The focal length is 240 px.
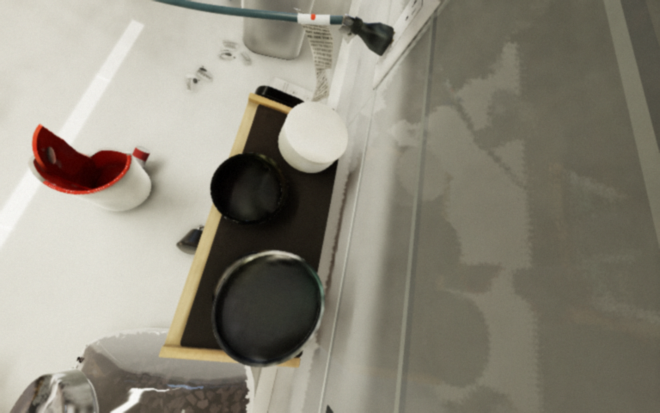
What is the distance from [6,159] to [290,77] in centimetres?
45.4

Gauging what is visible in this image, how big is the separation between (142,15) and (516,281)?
0.657m

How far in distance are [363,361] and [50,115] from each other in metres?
0.534

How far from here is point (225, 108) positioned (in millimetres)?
457

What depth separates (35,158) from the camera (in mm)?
261

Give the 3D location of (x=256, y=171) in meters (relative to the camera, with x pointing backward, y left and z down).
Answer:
(-0.248, 0.074, -0.035)

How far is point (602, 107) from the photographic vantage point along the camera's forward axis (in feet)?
0.278

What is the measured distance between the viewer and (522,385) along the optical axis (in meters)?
0.084

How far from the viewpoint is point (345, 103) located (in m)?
0.428

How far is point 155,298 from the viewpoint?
1.160 ft

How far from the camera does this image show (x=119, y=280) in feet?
1.129

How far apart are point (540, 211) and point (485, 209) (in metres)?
0.024

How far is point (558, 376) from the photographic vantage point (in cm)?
7.6

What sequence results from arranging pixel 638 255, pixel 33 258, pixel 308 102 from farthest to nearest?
pixel 33 258 → pixel 308 102 → pixel 638 255

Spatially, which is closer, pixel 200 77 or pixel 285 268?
pixel 285 268

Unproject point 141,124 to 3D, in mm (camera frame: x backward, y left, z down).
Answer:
(-401, 309, -134)
